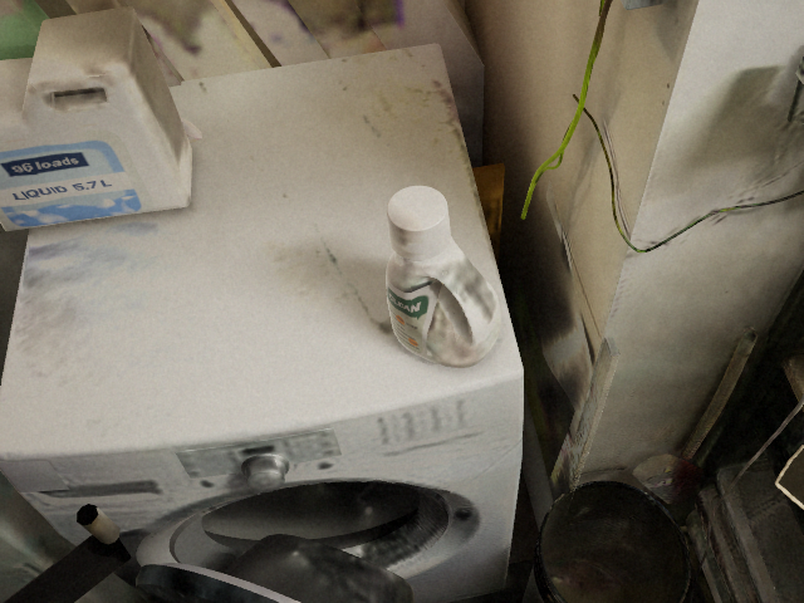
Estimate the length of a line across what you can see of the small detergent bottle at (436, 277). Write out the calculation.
Real size ≈ 11.2 cm
Opposite edges: (388, 304), (469, 260)
Apparent size = √((469 − 388)² + (304 − 260)²) = 92 px
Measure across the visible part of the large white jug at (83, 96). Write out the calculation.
Real size ≈ 28.3 cm
Opposite edges: (72, 15), (100, 218)
Apparent size = √((100 − 72)² + (218 − 15)²) = 205 px
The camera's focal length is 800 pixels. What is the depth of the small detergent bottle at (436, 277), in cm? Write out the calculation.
Depth = focal length × real size / apparent size = 800 × 11.2 / 92 = 97.4 cm
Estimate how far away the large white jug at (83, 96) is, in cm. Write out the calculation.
Depth = focal length × real size / apparent size = 800 × 28.3 / 205 = 110.4 cm
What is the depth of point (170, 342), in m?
1.078
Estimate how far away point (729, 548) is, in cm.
140.9
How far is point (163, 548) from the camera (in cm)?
126.9
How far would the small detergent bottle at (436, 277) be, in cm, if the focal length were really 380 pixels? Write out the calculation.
Depth = focal length × real size / apparent size = 380 × 11.2 / 92 = 46.3 cm
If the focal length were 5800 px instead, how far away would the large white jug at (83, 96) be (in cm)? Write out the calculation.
Depth = focal length × real size / apparent size = 5800 × 28.3 / 205 = 800.7 cm
